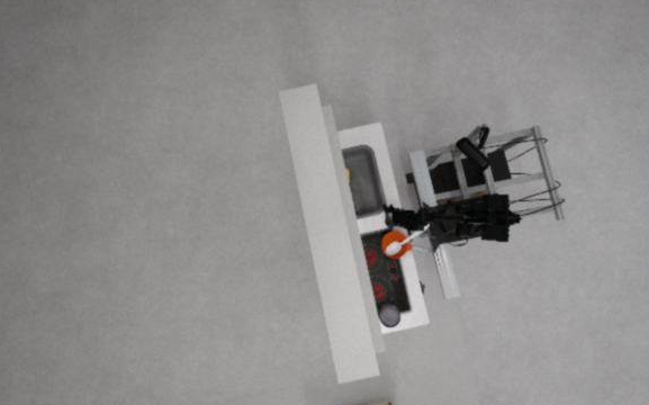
From this vantage point, how far off is the orange pan at [394, 237]? -> 124.3 centimetres
What depth would a depth sensor at the camera report for the point at [489, 205]? -> 82.7 centimetres
Is the distance from the camera to the point at [349, 322] greater than the distance to the point at [372, 316]? -> no
From this vantage point, how far off is the point at [542, 155]? -> 119.9 centimetres
Estimate how far from the lens the point at [304, 192] is. -> 84.1 centimetres
what is distance of the point at [357, 343] to the camera -> 80.3 centimetres
Guess how far the point at [316, 209] is from the lens. -> 83.6 centimetres
